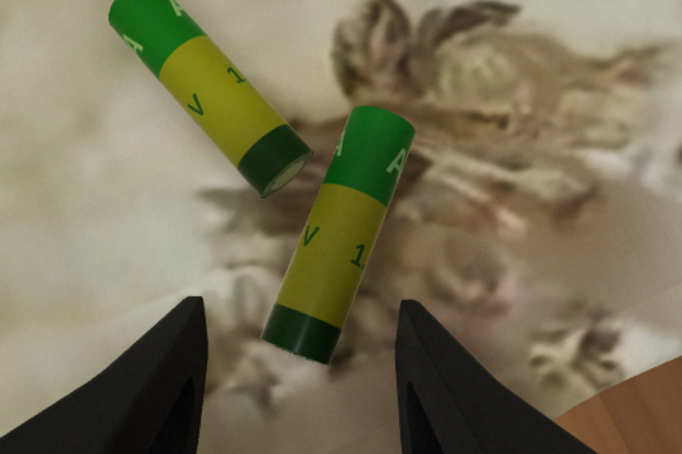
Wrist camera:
What is the longest dimension of the green-yellow battery at x=294, y=309? Give it in cm. A rough figure will do. Return JSON.
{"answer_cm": 5}
camera to the green-yellow battery at x=294, y=309 distance pls
Give it in cm. A rough figure will do. Return JSON.
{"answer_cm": 11}
